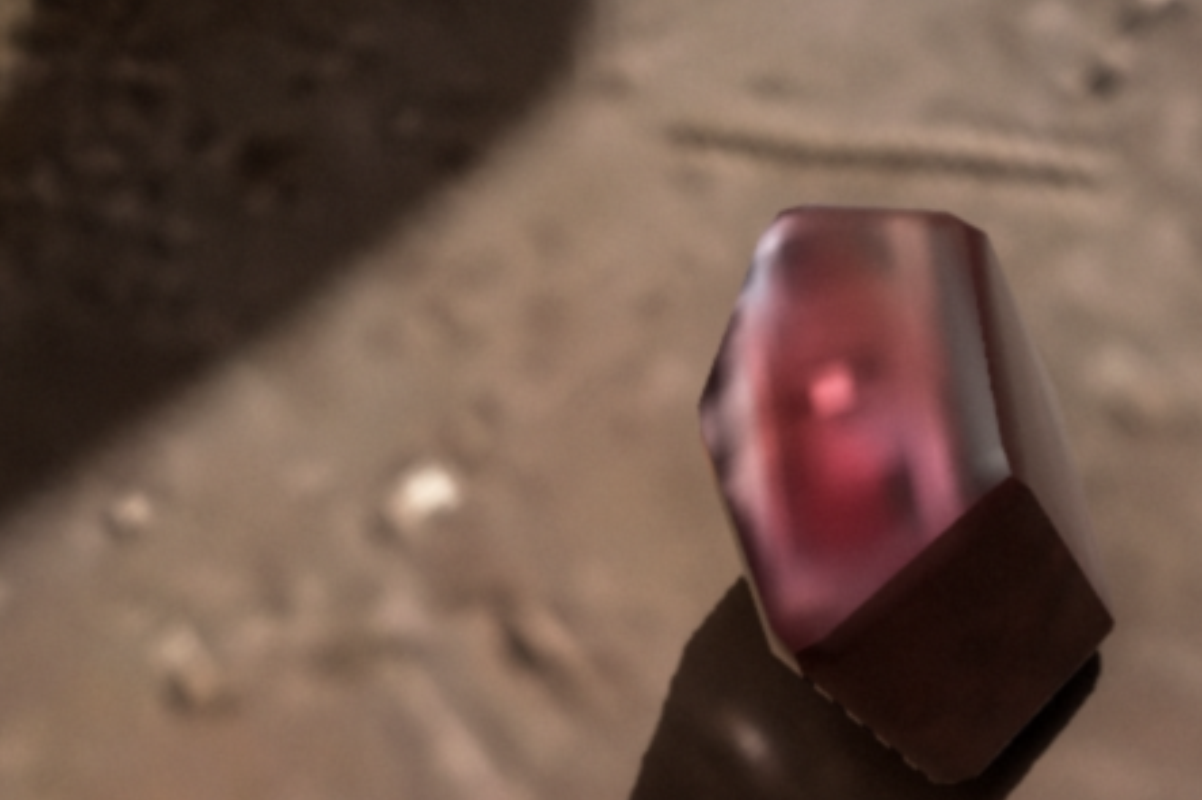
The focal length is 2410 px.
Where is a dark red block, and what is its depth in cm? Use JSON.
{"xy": [926, 443], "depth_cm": 21.9}
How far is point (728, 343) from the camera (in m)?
0.234
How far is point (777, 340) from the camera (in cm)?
23.0
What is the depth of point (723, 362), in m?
0.233
